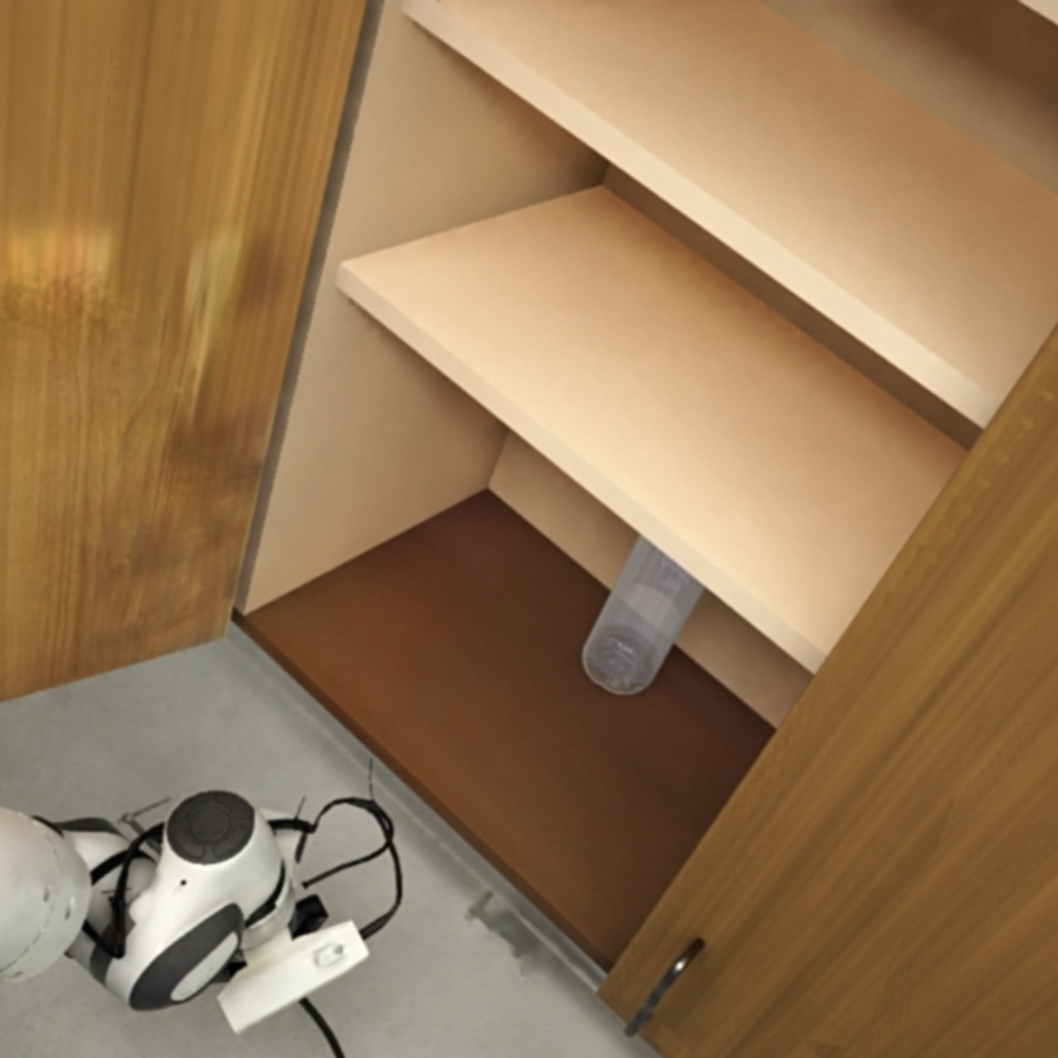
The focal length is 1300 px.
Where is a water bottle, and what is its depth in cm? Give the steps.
Position in the image: (630, 630)
Edges: (606, 601), (674, 640)
Size in pixels = sqrt((674 - 606)^2 + (640 - 601)^2) = 78 px
Real size ≈ 7.1 cm
Depth = focal length * real size / size in pixels = 1300 * 7.1 / 78 = 118.3 cm
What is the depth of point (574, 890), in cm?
104.4
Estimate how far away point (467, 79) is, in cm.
88.0
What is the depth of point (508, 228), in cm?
101.6
